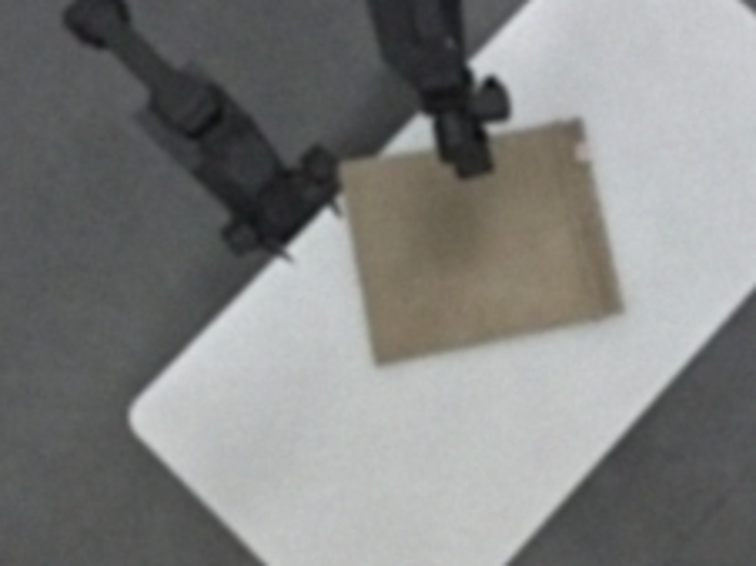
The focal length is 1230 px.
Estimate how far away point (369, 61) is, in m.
2.90
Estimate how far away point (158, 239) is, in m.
2.80
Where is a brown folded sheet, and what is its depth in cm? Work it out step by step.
Pixel: (429, 279)
Endpoints: (358, 264), (601, 216)
Size in pixels = sqrt((601 - 358)^2 + (264 - 216)^2) = 248 px
Real size ≈ 40.2 cm
Distance = focal length * real size / size in pixels = 1230 * 40.2 / 248 = 199.4 cm
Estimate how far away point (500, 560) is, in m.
1.91
